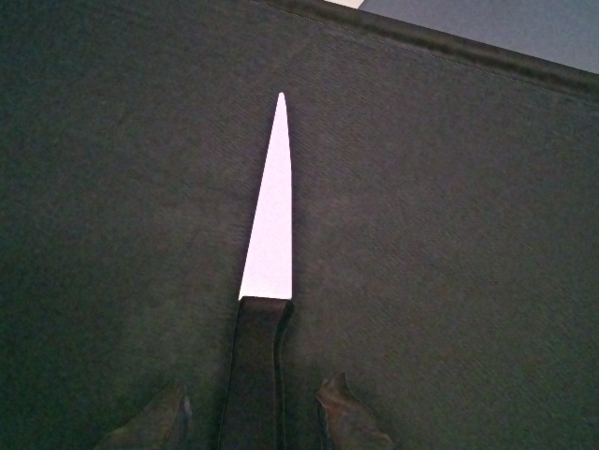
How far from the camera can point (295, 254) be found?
16.9 centimetres

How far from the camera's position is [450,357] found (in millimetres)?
153

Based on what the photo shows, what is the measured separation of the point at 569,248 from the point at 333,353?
0.082 metres

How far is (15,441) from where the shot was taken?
14.2 centimetres

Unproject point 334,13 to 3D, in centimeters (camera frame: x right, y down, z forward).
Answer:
(1.5, -8.8, 22.7)

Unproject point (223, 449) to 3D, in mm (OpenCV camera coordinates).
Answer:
(-18, 54, 130)

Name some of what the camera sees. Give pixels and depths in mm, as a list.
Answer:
- knife [258, 420]: 133 mm

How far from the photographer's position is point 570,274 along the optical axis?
0.543ft

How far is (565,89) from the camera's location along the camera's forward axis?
0.205 metres

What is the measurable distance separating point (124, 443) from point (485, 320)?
103mm

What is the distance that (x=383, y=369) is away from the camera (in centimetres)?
15.1

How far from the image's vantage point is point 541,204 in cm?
17.8

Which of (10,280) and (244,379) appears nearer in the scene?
(244,379)

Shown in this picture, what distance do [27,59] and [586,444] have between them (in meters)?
0.229

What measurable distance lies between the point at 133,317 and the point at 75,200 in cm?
4.8

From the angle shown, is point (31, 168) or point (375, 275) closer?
point (375, 275)

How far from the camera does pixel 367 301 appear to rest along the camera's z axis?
16.1 cm

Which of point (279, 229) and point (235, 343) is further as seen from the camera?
point (279, 229)
